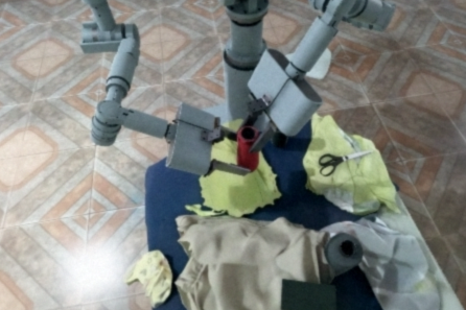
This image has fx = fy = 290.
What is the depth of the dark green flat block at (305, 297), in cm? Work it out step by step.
Actual size ≈ 11.5 cm
Edges: (281, 294), (336, 301)
Size in the image = √((336 - 281)² + (301 - 294)²) = 55 px
Distance from the camera = focal length × actual size / size in the image = 290 × 11.5 / 55 = 60.6 cm
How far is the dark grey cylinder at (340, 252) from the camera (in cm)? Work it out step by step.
Actual size ≈ 7.9 cm
Edges: (327, 260), (360, 243)
Size in the image = √((360 - 327)² + (260 - 243)²) = 37 px
Distance from the camera = focal length × actual size / size in the image = 290 × 7.9 / 37 = 61.9 cm
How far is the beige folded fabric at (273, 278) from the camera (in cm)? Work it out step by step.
Actual size ≈ 34.8 cm
Edges: (177, 277), (332, 280)
Size in the image = √((332 - 177)² + (280 - 277)²) = 155 px
Distance from the camera = focal length × actual size / size in the image = 290 × 34.8 / 155 = 65.1 cm
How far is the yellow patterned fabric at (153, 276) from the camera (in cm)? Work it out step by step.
Actual size ≈ 12.0 cm
Edges: (135, 261), (170, 291)
Size in the image = √((170 - 135)² + (291 - 261)²) = 46 px
Distance from the camera = focal length × actual size / size in the image = 290 × 12.0 / 46 = 75.7 cm
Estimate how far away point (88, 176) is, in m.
1.715
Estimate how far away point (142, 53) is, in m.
2.254
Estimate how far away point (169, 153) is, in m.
0.601
